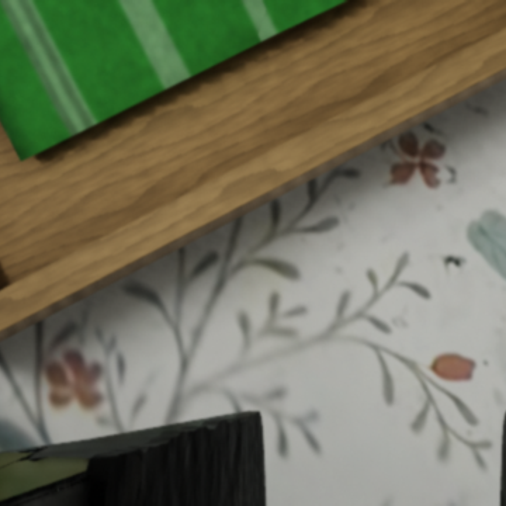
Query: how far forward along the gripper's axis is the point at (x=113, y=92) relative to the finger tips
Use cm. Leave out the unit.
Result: 15.9
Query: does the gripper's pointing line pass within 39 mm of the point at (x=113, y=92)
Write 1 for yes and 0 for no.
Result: 0
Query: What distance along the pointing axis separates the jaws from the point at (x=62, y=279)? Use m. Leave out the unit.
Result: 0.122
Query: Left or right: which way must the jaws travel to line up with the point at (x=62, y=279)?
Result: left
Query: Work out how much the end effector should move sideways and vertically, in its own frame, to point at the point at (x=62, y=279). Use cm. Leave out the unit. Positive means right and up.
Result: [-7.1, -1.8]
